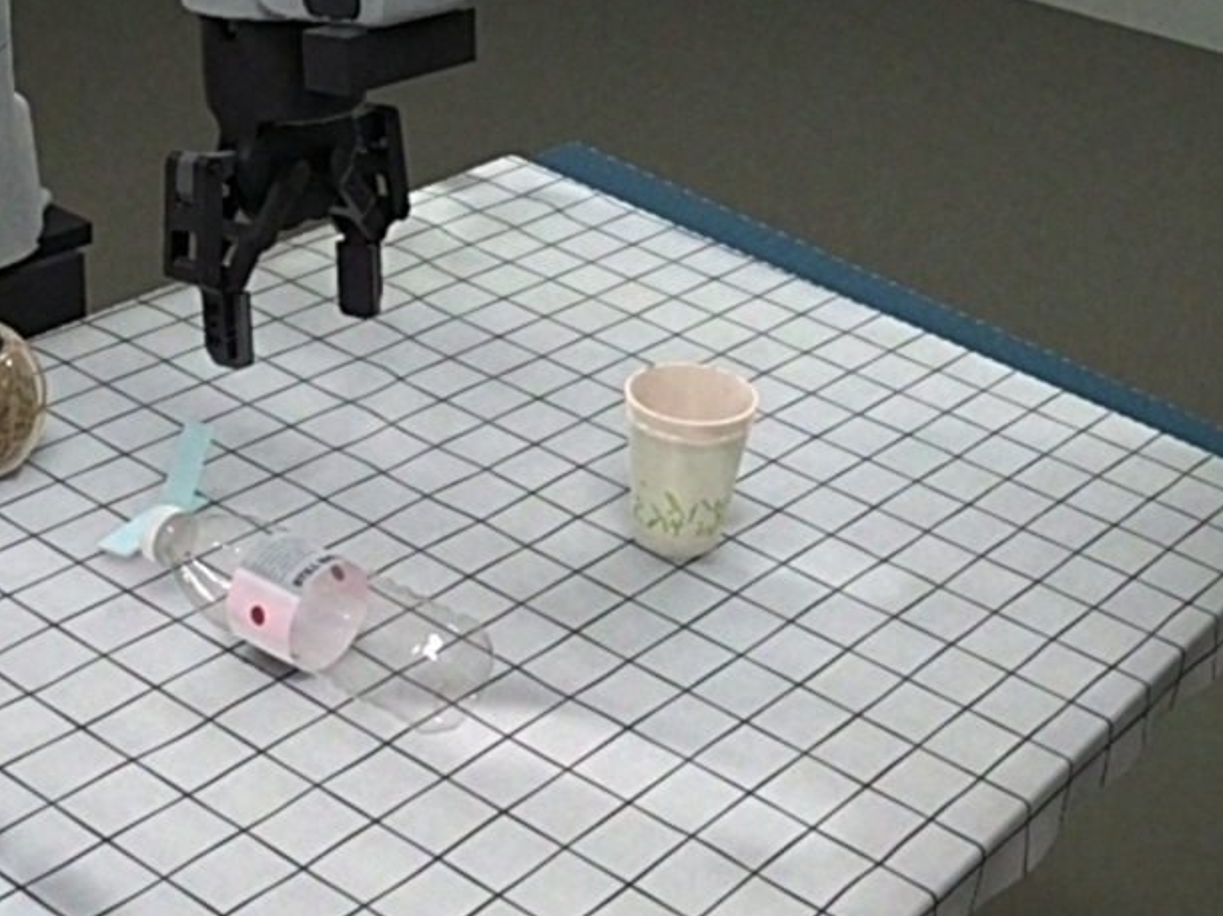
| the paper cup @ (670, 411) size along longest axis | 0.1 m |
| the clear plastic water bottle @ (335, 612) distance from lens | 1.1 m |
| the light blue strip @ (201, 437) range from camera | 1.3 m |
